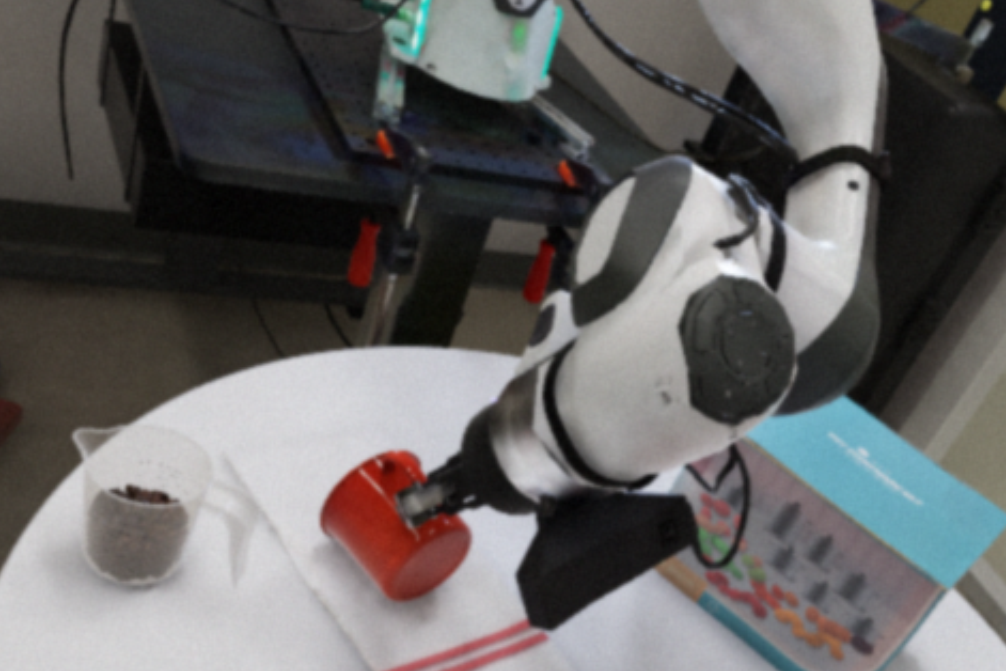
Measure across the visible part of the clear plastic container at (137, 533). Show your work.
True size ≈ 10.5 cm
Edge pixels: (161, 578), (167, 427)
Apparent size = √((167 - 161)² + (578 - 427)²) = 151 px
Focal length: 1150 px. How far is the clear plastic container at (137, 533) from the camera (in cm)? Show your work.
Distance from the camera = focal length × true size / apparent size = 1150 × 10.5 / 151 = 80.0 cm
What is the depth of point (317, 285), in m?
2.44
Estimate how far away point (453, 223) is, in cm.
123.3
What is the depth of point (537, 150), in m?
1.25
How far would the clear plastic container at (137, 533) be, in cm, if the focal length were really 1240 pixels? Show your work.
Distance from the camera = focal length × true size / apparent size = 1240 × 10.5 / 151 = 86.2 cm
